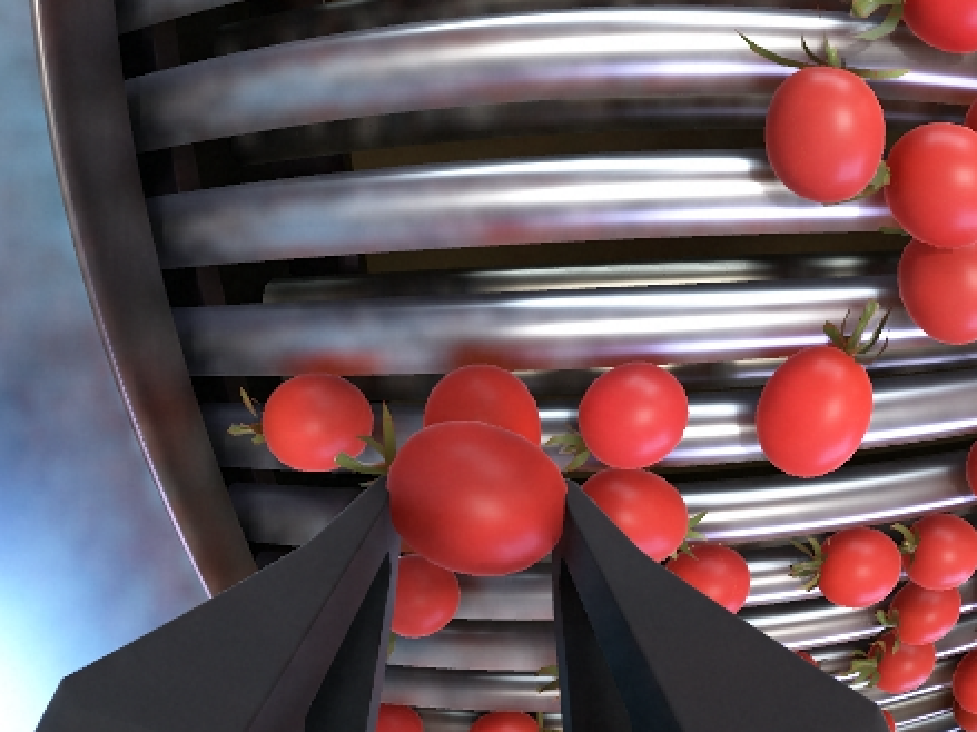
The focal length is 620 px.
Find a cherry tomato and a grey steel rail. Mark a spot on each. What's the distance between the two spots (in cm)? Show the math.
Cherry tomato: at (504, 517), depth ≈ 9.2 cm
Grey steel rail: at (147, 350), depth ≈ 12.9 cm
Difference across the image ≈ 8.2 cm
Depth difference = 12.9 - 9.2 = 3.7 cm
Distance = √(difference across the image² + depth difference²) = √(8.2² + 3.7²) = 9.0 cm
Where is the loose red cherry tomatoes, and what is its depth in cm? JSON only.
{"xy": [958, 201], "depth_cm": 9.2}
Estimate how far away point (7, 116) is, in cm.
9.1
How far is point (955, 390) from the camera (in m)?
0.137
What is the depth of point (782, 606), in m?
0.186
